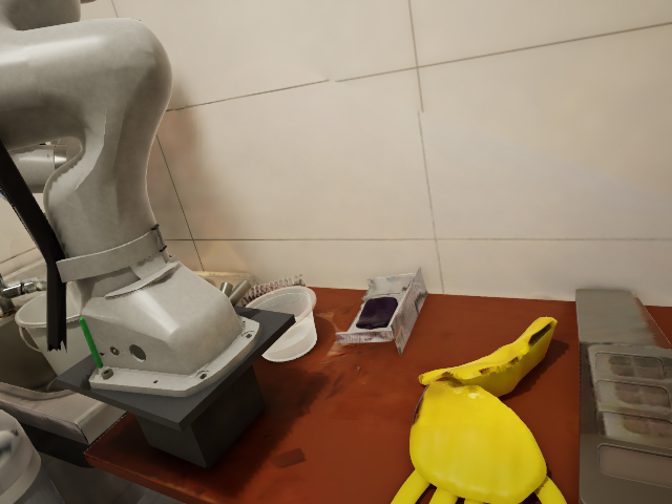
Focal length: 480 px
Checking: how far is the folded yellow rubber glove located at (537, 338) from my camera right now?
Options: 33.7 cm | 62.4 cm
62.4 cm
Checking: how far is point (103, 221) from my camera right now?
Options: 24.6 cm | 52.5 cm
52.5 cm
Checking: how far is point (58, 278) from my camera right now?
Options: 231.6 cm | 53.7 cm | 111.5 cm
53.7 cm
Checking: how far is the purple sponge located at (379, 314) from my camera right now?
Options: 19.7 cm | 39.4 cm | 157.9 cm | 78.9 cm
78.9 cm
Checking: how far is the white tray located at (407, 291) from my camera right now?
Options: 185.2 cm | 80.1 cm | 121.8 cm
80.1 cm
Checking: how far is point (41, 228) from my camera right now?
Options: 12.3 cm | 51.4 cm | 31.9 cm | 19.8 cm
51.4 cm
Need depth of point (61, 98) from the camera.
Options: 30.5 cm | 19.5 cm | 47.6 cm
47.6 cm
Of point (95, 424) and point (623, 425), which one is farther from the camera?
Options: point (623, 425) | point (95, 424)
point (95, 424)
